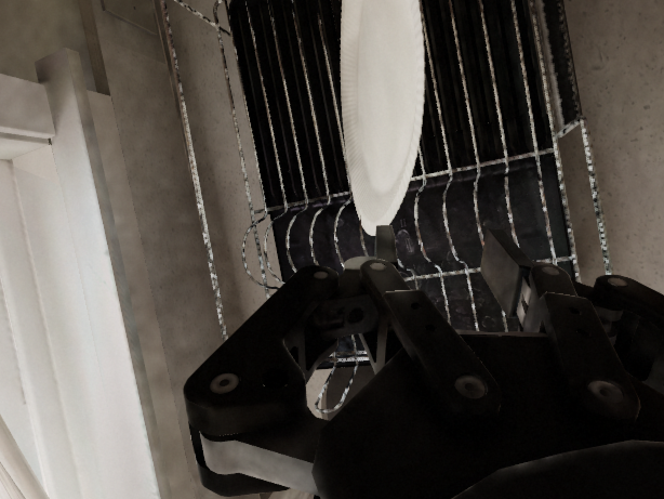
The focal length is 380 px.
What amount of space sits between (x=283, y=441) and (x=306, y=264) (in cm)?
37.2

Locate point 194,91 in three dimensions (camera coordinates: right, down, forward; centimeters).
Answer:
(-19.1, -22.1, 54.2)

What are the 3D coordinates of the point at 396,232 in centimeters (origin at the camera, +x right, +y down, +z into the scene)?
(7.0, -1.9, 40.4)

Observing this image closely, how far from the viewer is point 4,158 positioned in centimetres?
43.0

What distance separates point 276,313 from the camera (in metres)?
0.102

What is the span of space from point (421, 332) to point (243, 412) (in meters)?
0.040

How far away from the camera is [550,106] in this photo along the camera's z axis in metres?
0.306

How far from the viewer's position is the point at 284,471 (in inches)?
3.01

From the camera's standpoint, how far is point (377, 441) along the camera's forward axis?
0.069 meters

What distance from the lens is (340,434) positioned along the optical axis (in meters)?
0.071

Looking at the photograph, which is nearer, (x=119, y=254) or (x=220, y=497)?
(x=119, y=254)

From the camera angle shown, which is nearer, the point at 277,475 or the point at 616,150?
the point at 277,475

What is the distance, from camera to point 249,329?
0.096 metres

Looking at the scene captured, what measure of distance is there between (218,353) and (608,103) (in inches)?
17.59

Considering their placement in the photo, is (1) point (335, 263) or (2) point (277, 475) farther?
(1) point (335, 263)

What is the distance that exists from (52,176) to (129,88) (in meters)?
0.148

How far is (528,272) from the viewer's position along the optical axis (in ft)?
0.421

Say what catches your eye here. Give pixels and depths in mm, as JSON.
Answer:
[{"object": "plate", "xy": [369, 24], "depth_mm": 291}]
